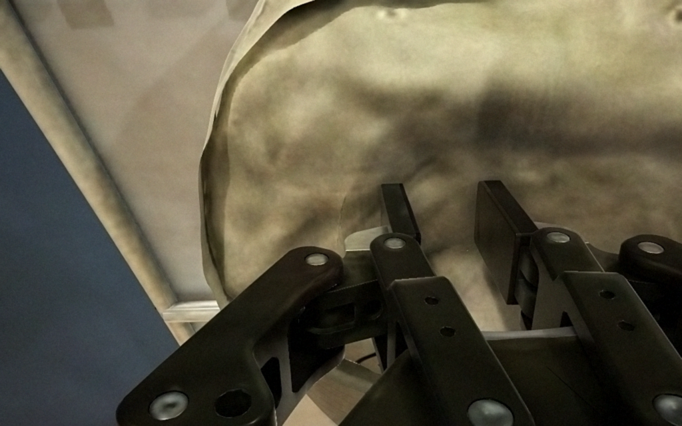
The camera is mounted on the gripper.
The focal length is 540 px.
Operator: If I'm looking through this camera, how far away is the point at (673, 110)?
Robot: Depth: 0.137 m.
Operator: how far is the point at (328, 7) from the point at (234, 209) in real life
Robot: Around 0.069 m, point to point.
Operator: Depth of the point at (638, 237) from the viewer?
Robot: About 0.126 m from the camera.
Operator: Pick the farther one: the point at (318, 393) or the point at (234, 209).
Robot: The point at (318, 393) is further.
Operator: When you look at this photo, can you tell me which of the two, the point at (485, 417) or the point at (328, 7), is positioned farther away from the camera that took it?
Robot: It would be the point at (328, 7).
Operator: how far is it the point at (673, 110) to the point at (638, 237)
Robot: Around 0.037 m.
